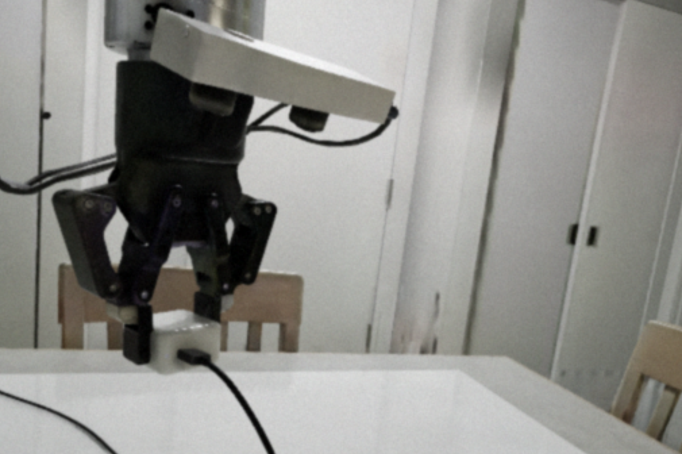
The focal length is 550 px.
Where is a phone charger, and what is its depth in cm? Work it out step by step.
Position in the image: (174, 334)
Edges: (150, 337), (220, 352)
Size in pixels = sqrt((220 - 150)^2 + (352 - 337)^2) = 72 px
Physical size: about 4.6 cm
Depth = focal length * physical size / size in pixels = 550 * 4.6 / 72 = 35.1 cm
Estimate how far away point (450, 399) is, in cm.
84.6
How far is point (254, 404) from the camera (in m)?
0.74
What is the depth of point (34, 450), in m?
0.56
